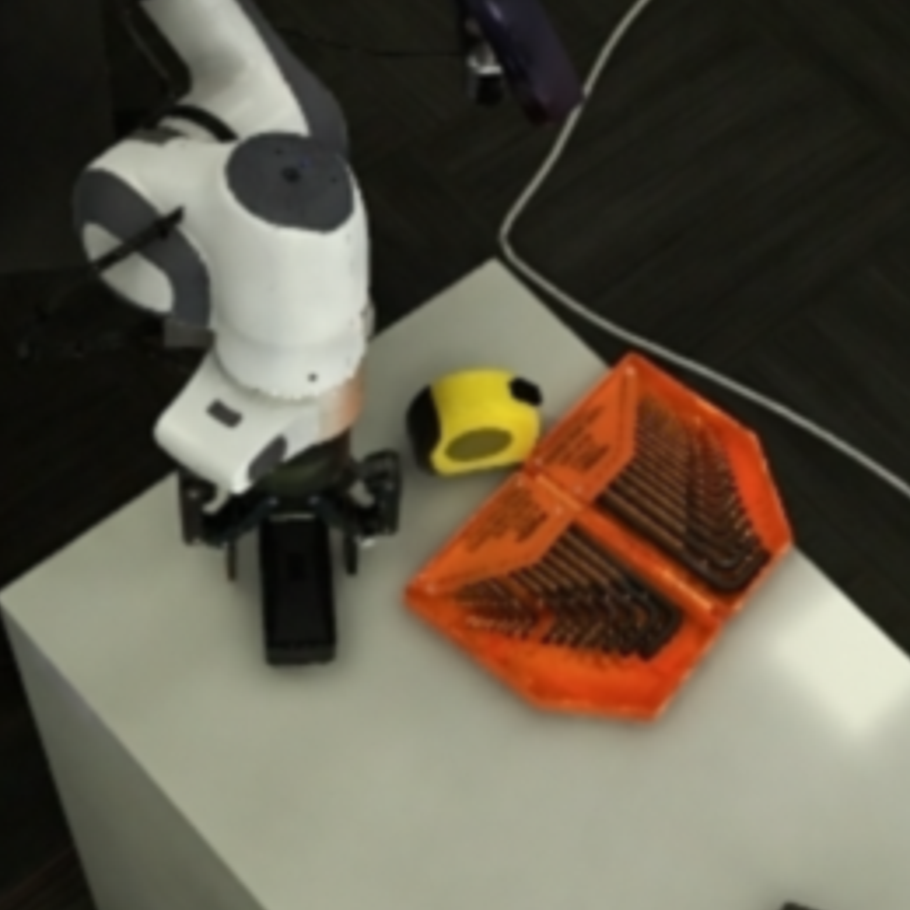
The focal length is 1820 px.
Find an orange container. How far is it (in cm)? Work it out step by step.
Position in the image: (558, 533)
Edges: (518, 472), (720, 630)
Apparent size = √((720 - 518)² + (630 - 472)²) = 256 px
Actual size ≈ 18.4 cm
Distance = focal length · actual size / apparent size = 1820 · 18.4 / 256 = 130.8 cm
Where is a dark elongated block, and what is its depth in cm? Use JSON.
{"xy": [285, 635], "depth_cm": 121.3}
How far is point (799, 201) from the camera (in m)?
2.868
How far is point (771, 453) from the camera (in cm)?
263.5
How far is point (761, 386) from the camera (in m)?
2.688
